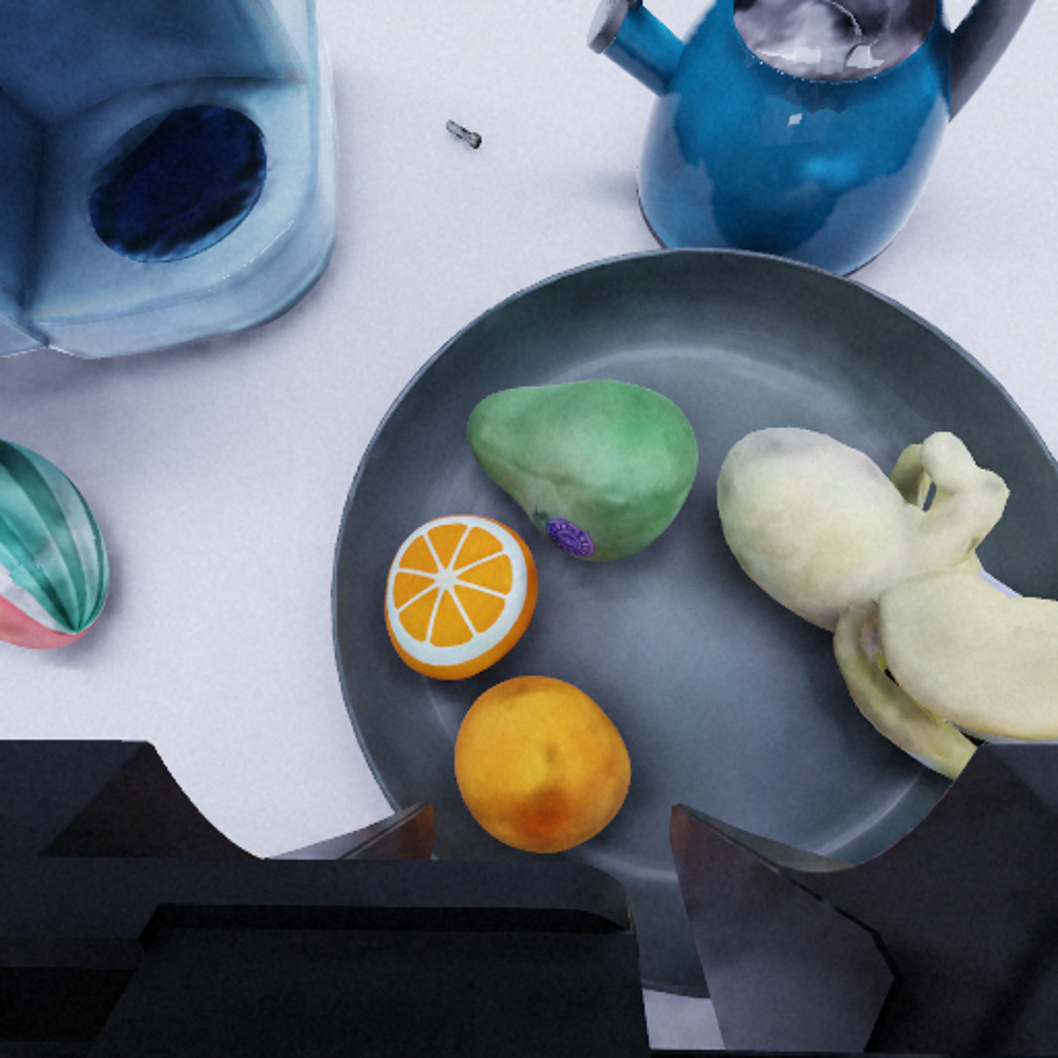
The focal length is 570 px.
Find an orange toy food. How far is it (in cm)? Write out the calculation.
Position in the image: (536, 761)
Endpoints: (475, 701), (602, 828)
Apparent size = √((602 - 475)² + (828 - 701)²) = 180 px
Real size ≈ 5.5 cm
Depth = focal length · real size / apparent size = 570 · 5.5 / 180 = 17.4 cm
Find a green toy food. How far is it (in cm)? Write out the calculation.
Position in the image: (612, 505)
Endpoints: (532, 386), (665, 530)
Apparent size = √((665 - 532)² + (530 - 386)²) = 196 px
Real size ≈ 6.8 cm
Depth = focal length · real size / apparent size = 570 · 6.8 / 196 = 19.8 cm
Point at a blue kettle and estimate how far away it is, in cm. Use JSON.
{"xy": [804, 160], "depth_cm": 20.4}
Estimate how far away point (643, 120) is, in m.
0.28
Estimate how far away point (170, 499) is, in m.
0.26
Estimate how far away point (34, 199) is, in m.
0.26
